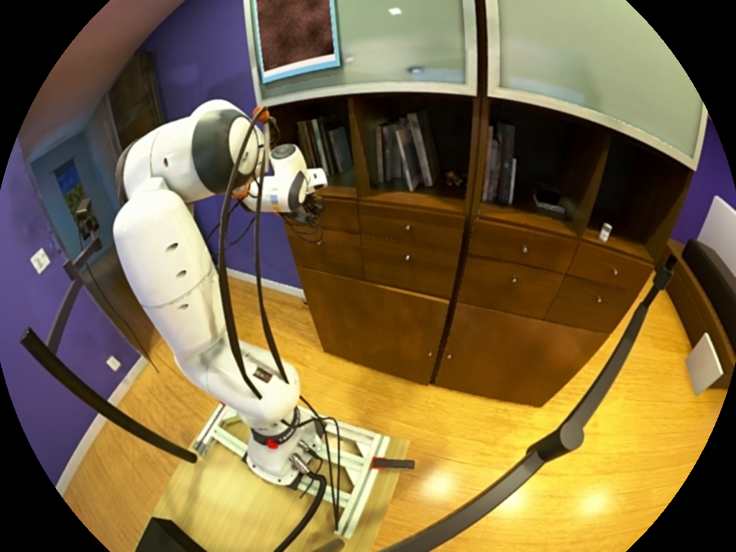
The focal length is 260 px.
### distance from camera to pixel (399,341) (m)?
It's roughly 1.212 metres from the lens.

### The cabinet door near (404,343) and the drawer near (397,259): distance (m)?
My estimate is 0.483 metres.

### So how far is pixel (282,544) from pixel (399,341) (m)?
~0.988 metres

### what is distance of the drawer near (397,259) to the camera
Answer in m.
Its depth is about 0.922 metres.

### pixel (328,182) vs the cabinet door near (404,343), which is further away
The cabinet door near (404,343) is further.

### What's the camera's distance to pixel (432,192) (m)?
Around 0.842 metres.

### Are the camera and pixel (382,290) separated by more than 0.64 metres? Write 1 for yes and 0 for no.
1

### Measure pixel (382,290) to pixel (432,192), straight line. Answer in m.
The distance is about 0.424 metres.

